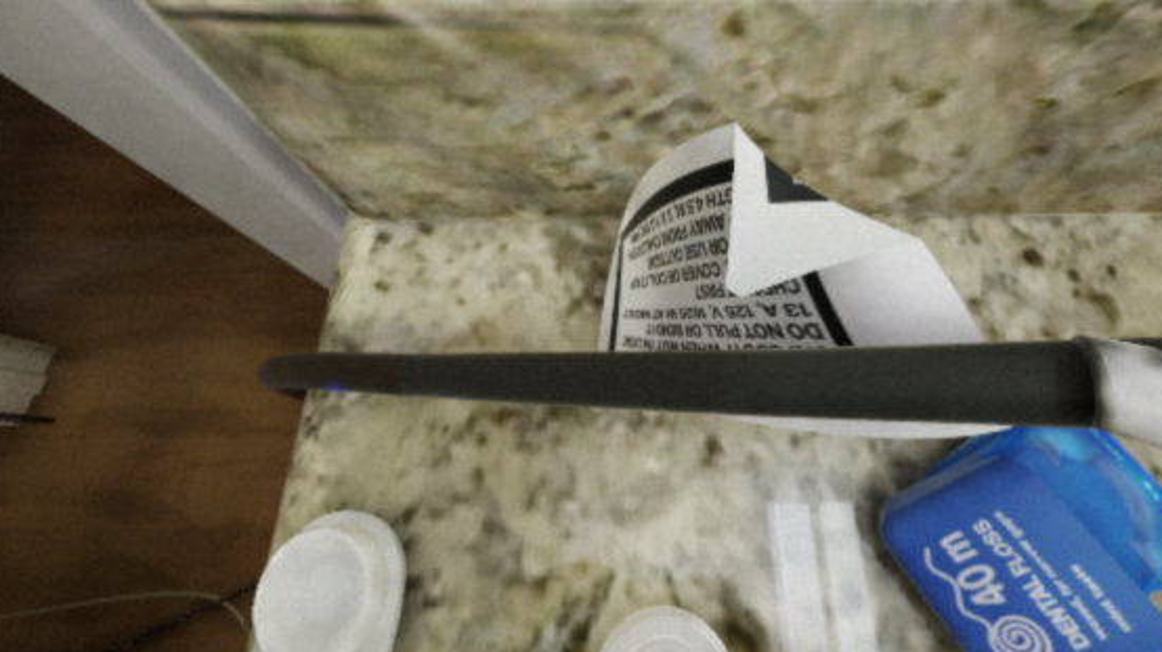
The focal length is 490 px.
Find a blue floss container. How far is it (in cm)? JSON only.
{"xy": [1043, 592], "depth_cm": 9.7}
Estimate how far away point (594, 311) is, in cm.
14.2
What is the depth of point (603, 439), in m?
0.128
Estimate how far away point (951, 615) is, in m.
0.103
